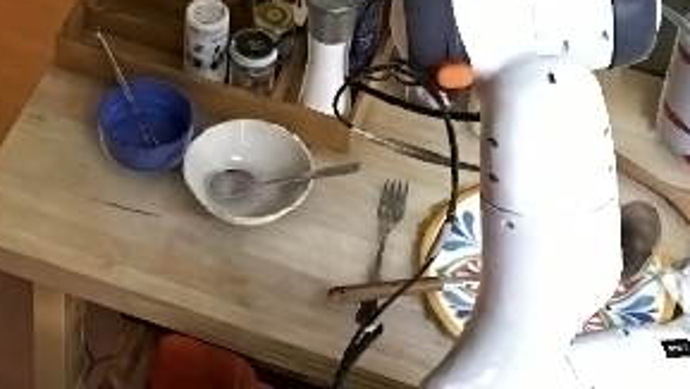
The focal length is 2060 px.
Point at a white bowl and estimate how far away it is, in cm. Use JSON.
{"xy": [230, 139], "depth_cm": 230.4}
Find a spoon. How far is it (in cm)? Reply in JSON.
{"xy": [230, 187], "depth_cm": 228.0}
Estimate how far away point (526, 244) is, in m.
1.612
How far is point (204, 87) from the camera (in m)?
2.353
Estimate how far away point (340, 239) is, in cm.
224.4
